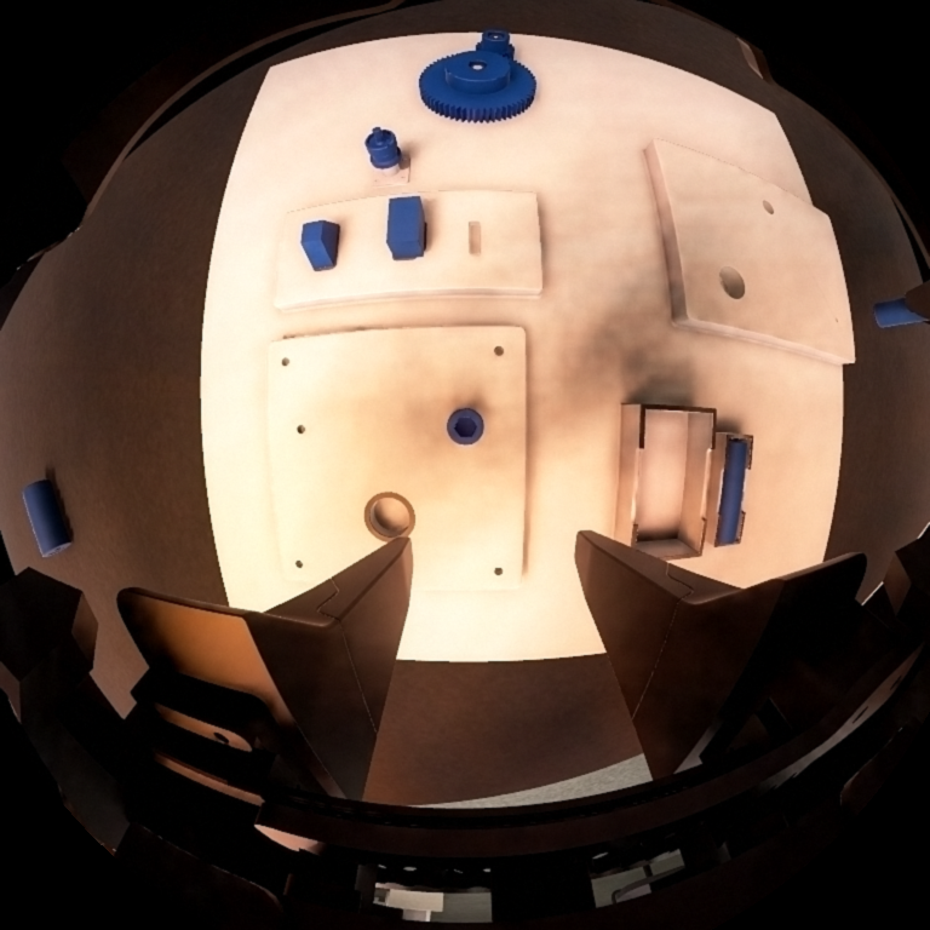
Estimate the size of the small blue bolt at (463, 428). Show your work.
True span ≈ 1.2 cm
Edge pixels: (453, 439), (478, 414)
Apparent span = √((478 − 453)² + (439 − 414)²) = 35 px
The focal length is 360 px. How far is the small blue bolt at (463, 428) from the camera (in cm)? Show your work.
Distance from the camera = focal length × true span ÷ apparent span = 360 × 1.2 ÷ 35 = 12.3 cm
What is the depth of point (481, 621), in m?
0.16
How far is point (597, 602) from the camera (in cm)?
8.7
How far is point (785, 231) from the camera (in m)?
0.12
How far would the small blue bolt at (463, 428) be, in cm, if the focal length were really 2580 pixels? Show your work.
Distance from the camera = focal length × true span ÷ apparent span = 2580 × 1.2 ÷ 35 = 88.5 cm
